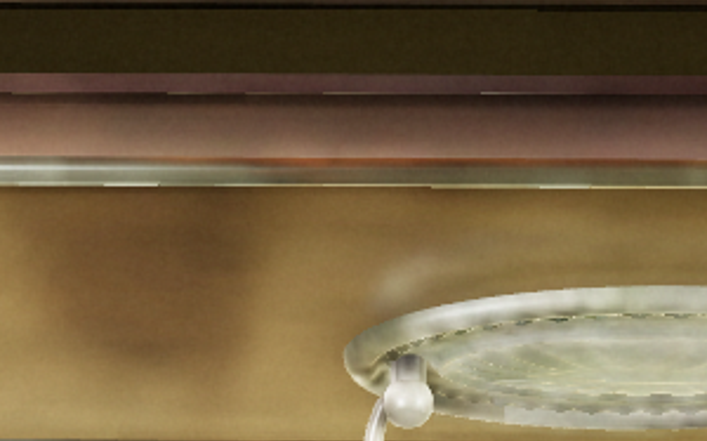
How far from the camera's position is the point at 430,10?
9.8cm

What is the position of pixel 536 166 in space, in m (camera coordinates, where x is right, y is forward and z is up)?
(0.022, 0.107, 0.007)

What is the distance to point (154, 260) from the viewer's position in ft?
0.430

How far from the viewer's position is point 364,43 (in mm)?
102

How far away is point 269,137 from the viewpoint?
0.111 metres

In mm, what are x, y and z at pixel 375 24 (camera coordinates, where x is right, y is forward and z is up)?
(3, 100, 22)

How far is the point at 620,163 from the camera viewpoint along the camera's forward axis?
0.349 ft

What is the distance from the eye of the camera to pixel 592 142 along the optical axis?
108mm

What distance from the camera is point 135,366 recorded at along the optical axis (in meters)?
0.163

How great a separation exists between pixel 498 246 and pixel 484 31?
0.035 metres

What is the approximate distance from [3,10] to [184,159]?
0.026m

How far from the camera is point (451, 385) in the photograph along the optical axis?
16.3cm

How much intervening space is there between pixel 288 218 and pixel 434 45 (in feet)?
0.106

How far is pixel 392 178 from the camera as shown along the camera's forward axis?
4.26 inches

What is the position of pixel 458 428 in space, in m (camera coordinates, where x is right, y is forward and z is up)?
(0.021, 0.183, -0.042)
